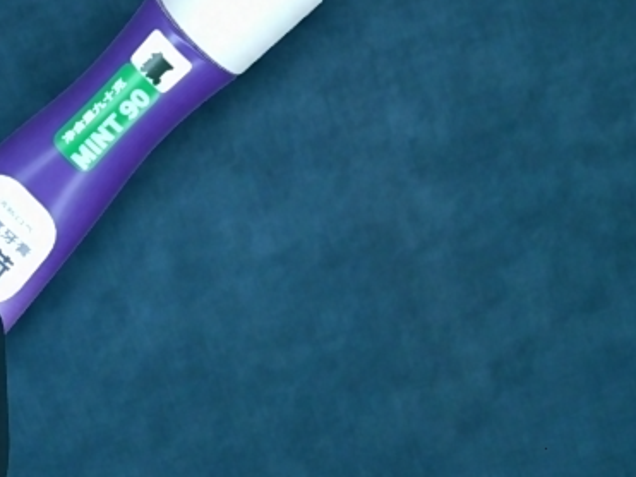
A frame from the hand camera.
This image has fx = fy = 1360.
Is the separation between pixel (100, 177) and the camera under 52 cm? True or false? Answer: true
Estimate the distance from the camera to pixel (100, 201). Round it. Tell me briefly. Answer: Around 37 cm.
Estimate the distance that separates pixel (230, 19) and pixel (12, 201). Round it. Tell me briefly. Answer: Straight line: 8 cm.
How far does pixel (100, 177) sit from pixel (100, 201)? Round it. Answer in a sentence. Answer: It's about 1 cm.
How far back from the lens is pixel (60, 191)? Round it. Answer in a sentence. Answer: Pixel (60, 191) sits about 36 cm away.
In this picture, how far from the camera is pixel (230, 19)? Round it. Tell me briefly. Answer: Around 35 cm.
